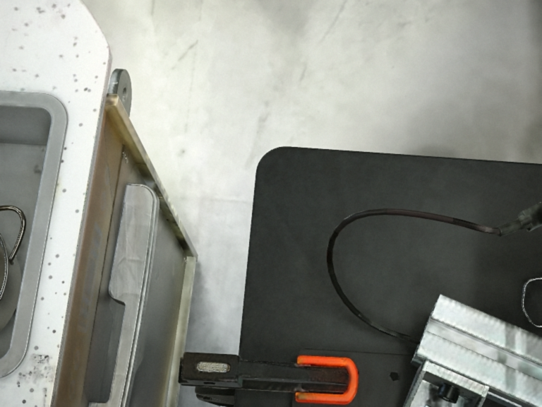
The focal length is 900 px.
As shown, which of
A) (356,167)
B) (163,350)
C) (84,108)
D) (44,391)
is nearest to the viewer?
(356,167)

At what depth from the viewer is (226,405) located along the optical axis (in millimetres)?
653

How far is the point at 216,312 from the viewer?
1.31m

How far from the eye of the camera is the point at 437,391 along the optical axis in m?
0.53

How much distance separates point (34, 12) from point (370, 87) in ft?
2.27

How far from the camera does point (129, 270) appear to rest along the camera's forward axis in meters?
0.88

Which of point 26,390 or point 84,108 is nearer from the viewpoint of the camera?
point 26,390

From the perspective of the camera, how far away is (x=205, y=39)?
1.46 metres

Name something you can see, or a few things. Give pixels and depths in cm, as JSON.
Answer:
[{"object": "clamp", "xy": [250, 375], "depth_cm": 53.2}]

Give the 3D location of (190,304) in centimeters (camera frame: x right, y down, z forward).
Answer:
(-11.7, 14.5, 129.4)

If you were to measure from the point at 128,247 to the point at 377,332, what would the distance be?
1.236 ft

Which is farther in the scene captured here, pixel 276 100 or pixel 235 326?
pixel 276 100

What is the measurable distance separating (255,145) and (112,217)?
54.2 centimetres

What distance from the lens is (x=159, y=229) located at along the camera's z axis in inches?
43.35

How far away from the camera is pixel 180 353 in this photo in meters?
1.26

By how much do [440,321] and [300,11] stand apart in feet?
3.31

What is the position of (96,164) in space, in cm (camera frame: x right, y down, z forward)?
(-15.7, -3.5, 80.6)

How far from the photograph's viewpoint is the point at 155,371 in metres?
1.15
